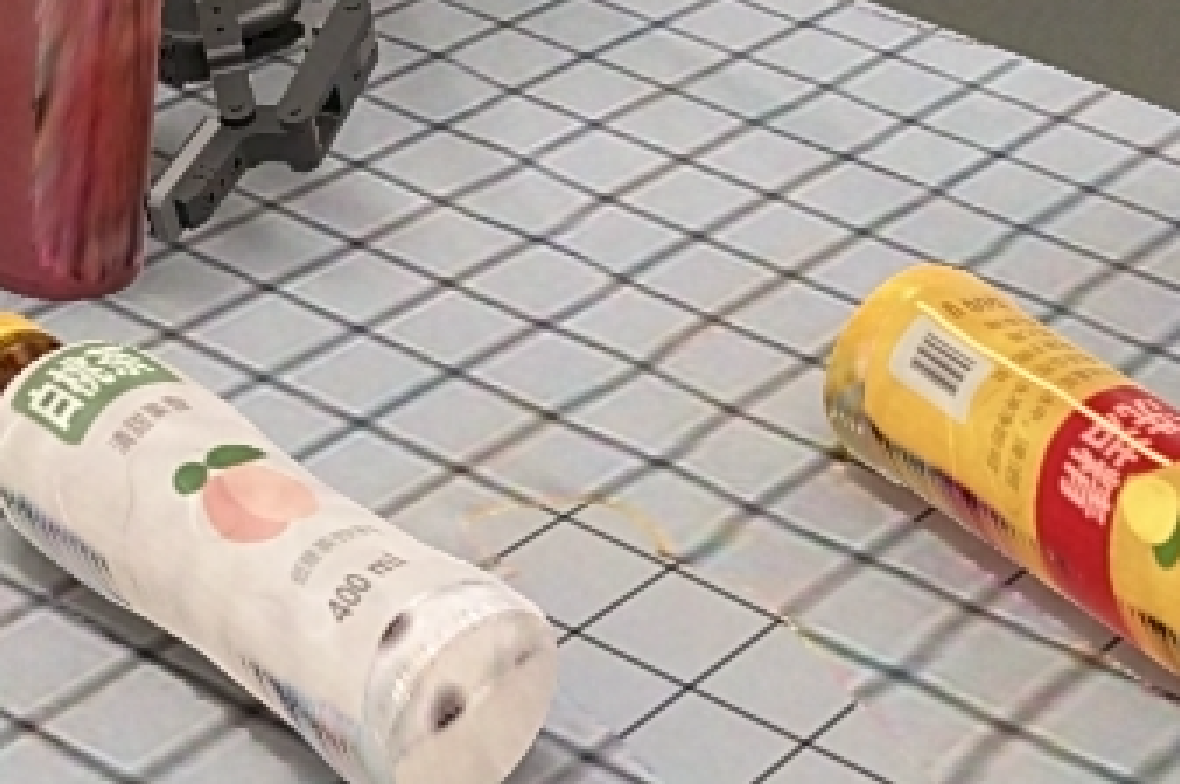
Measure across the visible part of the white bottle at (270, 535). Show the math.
Actual size ≈ 5.4 cm
Edge pixels: (197, 646), (311, 475)
Size in pixels = sqrt((311 - 197)^2 + (646 - 475)^2) = 206 px
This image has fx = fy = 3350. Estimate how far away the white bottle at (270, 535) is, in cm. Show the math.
Depth = focal length * actual size / size in pixels = 3350 * 5.4 / 206 = 87.8 cm
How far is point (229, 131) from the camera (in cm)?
107.3
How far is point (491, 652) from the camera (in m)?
0.843
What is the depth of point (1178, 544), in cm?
93.2
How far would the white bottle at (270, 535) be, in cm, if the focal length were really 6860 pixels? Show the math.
Depth = focal length * actual size / size in pixels = 6860 * 5.4 / 206 = 179.8 cm
